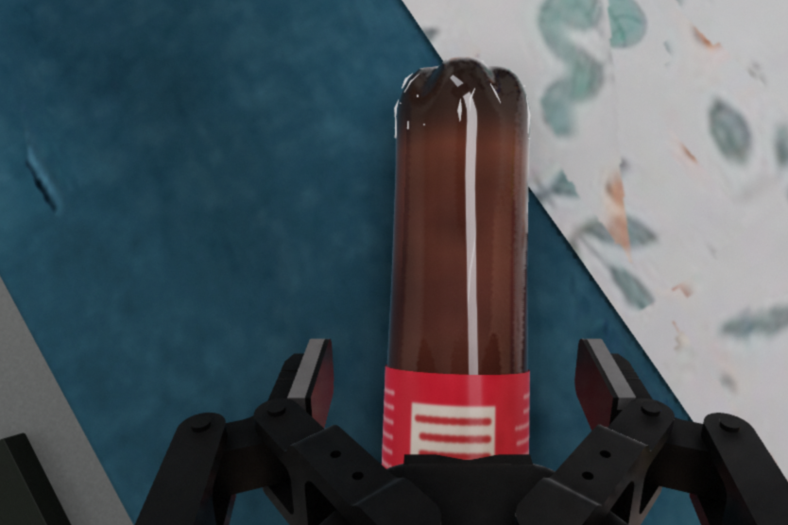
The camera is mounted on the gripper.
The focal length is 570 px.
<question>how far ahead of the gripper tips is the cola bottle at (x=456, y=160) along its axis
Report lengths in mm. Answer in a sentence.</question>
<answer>Moving straight along its axis, the tool tip reaches the level of the cola bottle at (x=456, y=160) after 38 mm.</answer>
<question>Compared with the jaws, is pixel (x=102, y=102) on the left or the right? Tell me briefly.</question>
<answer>In this image, pixel (x=102, y=102) sits on the gripper's left.</answer>
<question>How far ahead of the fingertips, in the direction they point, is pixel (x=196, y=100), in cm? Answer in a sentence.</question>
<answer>Ignoring sideways offset, pixel (x=196, y=100) is ahead of the fingertips along the gripper's pointing direction by 11.0 cm.</answer>
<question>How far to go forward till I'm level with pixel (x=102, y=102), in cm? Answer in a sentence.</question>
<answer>Moving straight along its axis, the tool tip reaches the level of pixel (x=102, y=102) after 11.0 cm.</answer>
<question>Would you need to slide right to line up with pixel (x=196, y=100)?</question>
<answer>Nope.</answer>
